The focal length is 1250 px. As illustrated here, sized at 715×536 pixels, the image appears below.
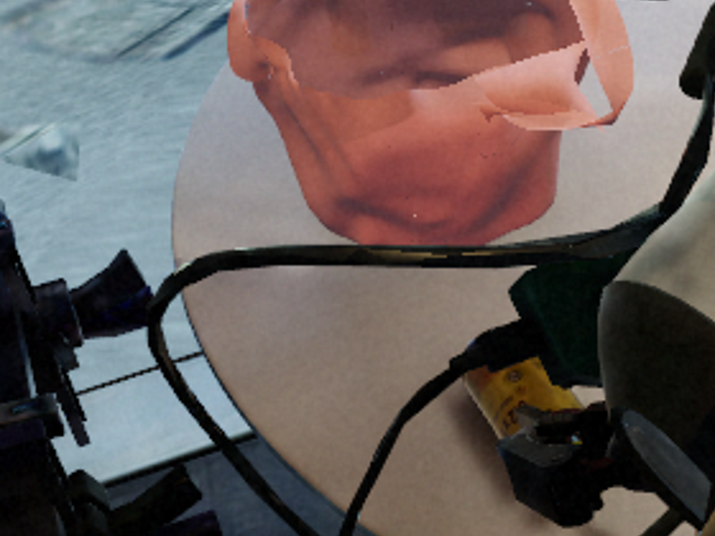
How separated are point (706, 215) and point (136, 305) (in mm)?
702

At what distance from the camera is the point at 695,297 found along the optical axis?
29.5 centimetres

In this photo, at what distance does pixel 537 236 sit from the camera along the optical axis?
85.8 cm

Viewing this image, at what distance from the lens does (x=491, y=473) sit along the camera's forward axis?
28.17 inches

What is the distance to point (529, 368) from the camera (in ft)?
2.315

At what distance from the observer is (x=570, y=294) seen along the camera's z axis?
0.414 metres

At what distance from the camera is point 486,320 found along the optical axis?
80.5 cm

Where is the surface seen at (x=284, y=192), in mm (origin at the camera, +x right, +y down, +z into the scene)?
(-54, -55, 925)

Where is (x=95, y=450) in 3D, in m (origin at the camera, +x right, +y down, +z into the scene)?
(-0.454, 0.317, 2.123)

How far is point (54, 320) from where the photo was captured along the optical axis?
92.0cm

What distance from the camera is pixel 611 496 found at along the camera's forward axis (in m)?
0.696

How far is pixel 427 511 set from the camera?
700mm

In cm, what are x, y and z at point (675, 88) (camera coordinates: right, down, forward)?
(23.2, -13.2, 96.0)
